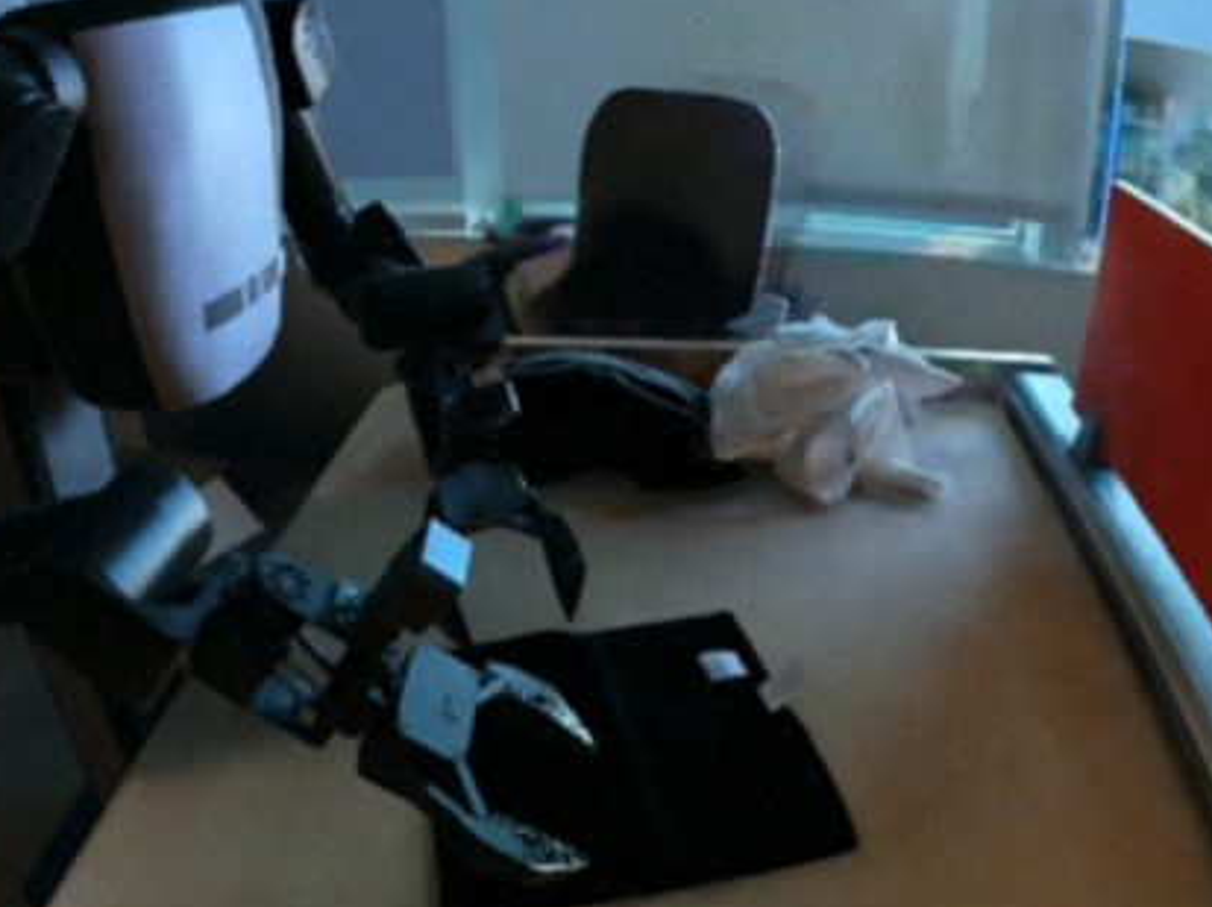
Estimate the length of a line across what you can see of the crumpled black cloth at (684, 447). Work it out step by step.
Actual span ≈ 13.7 cm
Edges: (643, 422), (739, 481)
Span in pixels = √((739 - 643)² + (481 - 422)²) = 113 px
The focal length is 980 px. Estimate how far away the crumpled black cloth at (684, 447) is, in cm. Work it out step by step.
Depth = focal length · actual span / span in pixels = 980 · 13.7 / 113 = 118.8 cm
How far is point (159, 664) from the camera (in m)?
0.475
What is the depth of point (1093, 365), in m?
1.093
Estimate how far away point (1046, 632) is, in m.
0.897
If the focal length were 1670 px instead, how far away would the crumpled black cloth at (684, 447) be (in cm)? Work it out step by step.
Depth = focal length · actual span / span in pixels = 1670 · 13.7 / 113 = 202.5 cm
